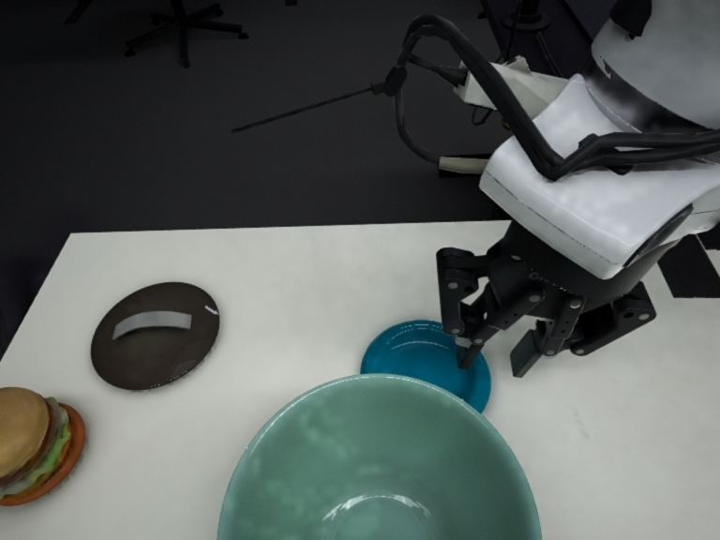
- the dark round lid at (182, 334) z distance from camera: 425 mm
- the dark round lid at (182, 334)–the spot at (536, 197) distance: 346 mm
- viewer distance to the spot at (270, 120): 189 mm
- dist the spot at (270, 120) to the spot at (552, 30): 857 mm
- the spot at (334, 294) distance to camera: 458 mm
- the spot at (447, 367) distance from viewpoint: 399 mm
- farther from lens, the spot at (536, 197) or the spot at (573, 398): The spot at (573, 398)
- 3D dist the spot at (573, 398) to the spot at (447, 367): 100 mm
